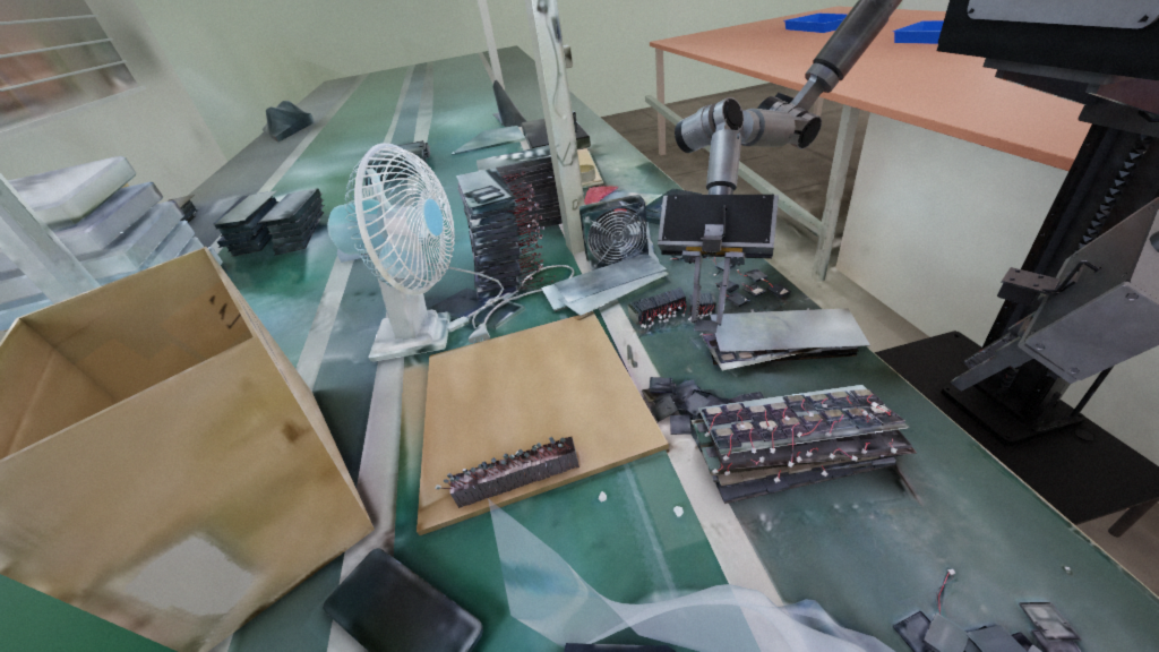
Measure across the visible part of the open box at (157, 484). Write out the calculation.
True size ~ 42.0 cm
Endpoints: (32, 312), (254, 617)
Apparent size = sqrt((254 - 32)**2 + (617 - 312)**2) = 377 px
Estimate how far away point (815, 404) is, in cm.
54.3
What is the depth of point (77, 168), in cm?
105.9
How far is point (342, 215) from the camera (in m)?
0.698
